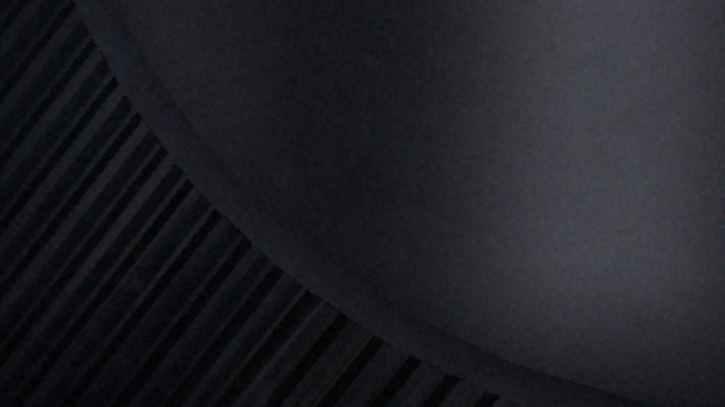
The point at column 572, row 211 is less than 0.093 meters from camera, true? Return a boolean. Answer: True
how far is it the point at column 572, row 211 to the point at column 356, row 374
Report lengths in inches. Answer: 0.6 inches
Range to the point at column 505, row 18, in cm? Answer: 4.3 centimeters
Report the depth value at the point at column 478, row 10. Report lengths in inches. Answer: 1.7 inches
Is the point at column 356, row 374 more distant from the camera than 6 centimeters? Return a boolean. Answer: False
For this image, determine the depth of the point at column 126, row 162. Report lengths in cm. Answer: 4.1 centimeters
